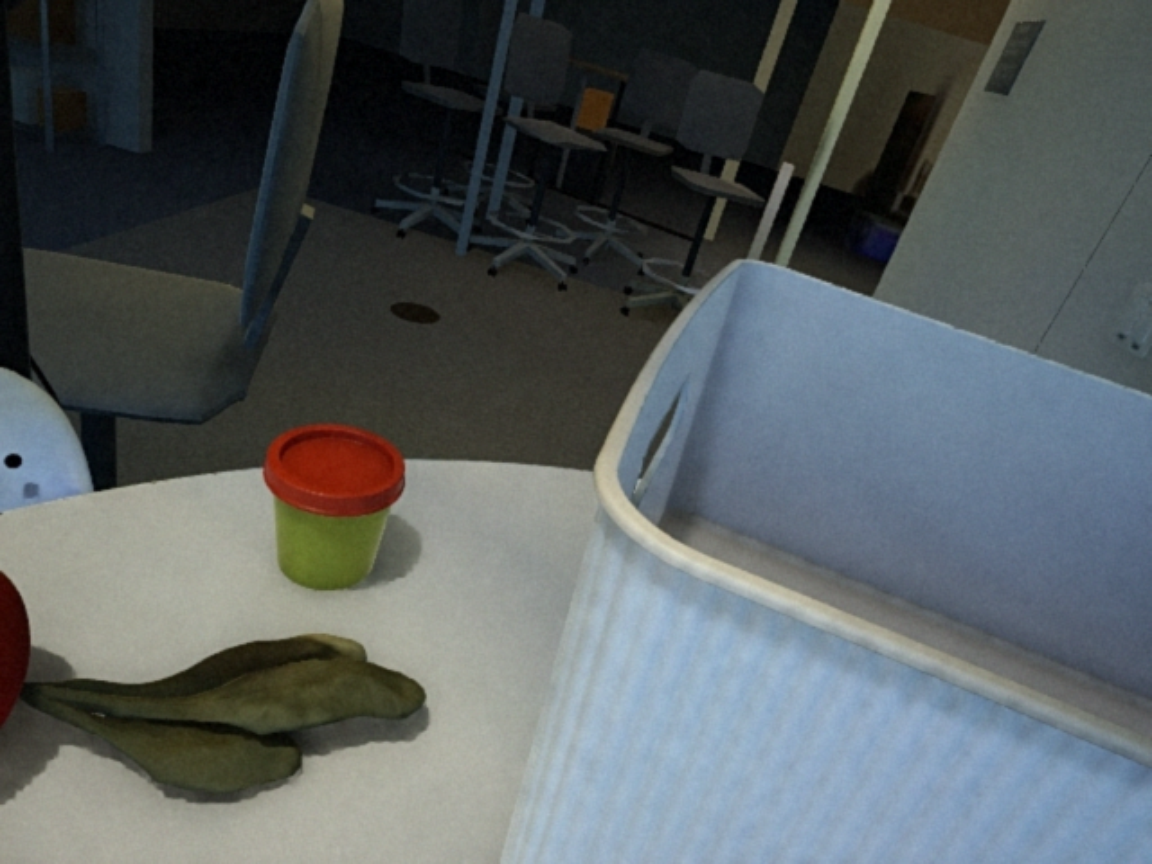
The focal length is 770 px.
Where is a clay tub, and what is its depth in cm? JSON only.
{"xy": [332, 567], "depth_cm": 32.8}
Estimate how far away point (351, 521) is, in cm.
31.6
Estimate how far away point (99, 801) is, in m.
0.235
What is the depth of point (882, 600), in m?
0.439
